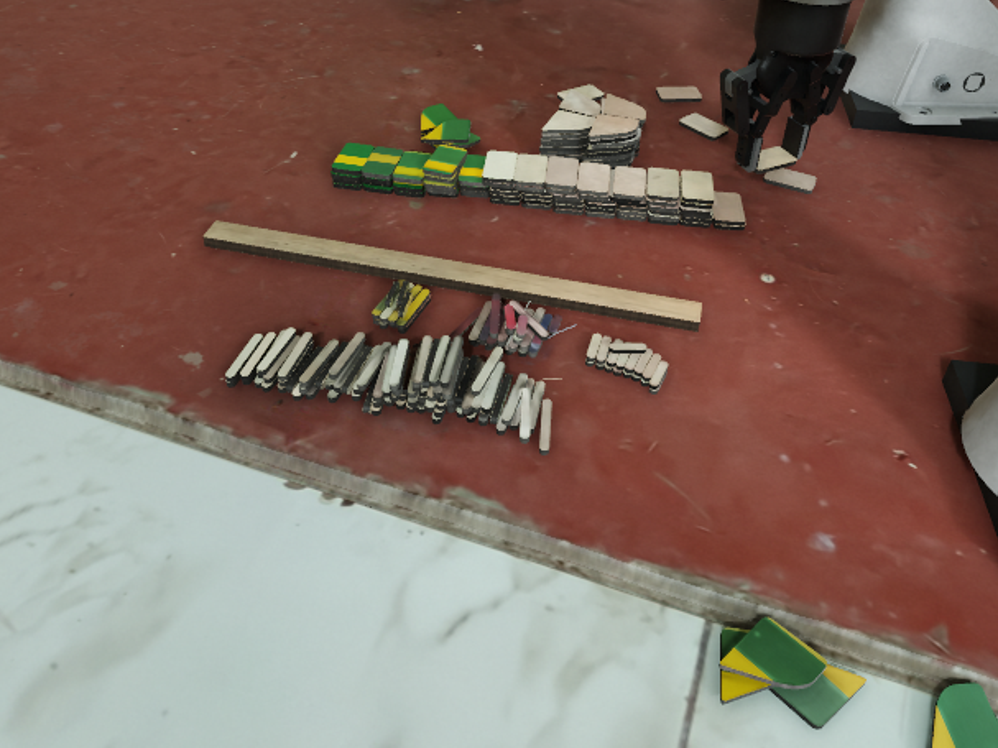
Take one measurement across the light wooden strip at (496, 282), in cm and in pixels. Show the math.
Actual size ≈ 42.0 cm
Edges: (203, 233), (700, 317)
Size in pixels = √((700 − 203)² + (317 − 233)²) = 504 px
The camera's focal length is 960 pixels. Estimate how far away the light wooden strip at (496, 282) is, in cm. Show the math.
Depth = focal length × actual size / size in pixels = 960 × 42.0 / 504 = 80.0 cm
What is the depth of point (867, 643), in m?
0.55
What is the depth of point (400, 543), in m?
0.60
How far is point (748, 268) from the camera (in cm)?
82.6
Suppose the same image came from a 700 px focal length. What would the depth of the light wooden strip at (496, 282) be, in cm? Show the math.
Depth = focal length × actual size / size in pixels = 700 × 42.0 / 504 = 58.3 cm
